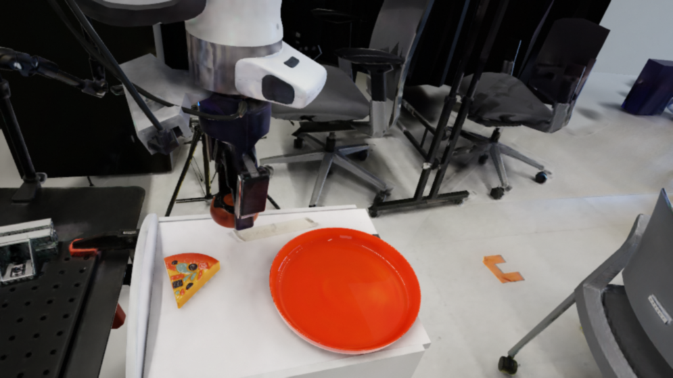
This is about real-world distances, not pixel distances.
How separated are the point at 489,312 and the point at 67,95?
6.194 feet

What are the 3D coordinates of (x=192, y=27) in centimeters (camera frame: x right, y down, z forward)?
(-12.2, -13.7, 33.8)

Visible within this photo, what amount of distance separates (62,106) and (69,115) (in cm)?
4.5

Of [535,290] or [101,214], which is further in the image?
[535,290]

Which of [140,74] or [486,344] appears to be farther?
[486,344]

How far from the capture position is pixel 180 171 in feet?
6.48

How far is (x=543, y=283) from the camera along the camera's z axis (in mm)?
1716

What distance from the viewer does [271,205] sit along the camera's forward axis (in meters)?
1.87

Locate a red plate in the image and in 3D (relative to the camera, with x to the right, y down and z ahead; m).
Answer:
(342, 298), at (0.007, 0.132, 0.477)

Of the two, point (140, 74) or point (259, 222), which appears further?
point (259, 222)

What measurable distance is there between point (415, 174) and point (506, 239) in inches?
23.75

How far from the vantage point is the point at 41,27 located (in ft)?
4.75

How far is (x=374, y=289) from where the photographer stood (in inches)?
19.53

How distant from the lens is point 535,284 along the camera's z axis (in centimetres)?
170.6

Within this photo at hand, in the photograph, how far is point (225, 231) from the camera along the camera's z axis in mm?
545

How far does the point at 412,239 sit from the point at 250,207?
4.846 feet

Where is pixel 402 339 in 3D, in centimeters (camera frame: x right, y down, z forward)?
(7.4, 17.0, 44.9)

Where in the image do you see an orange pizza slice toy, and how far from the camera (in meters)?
(183, 272), 0.460 meters

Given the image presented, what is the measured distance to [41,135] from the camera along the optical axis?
167.6cm
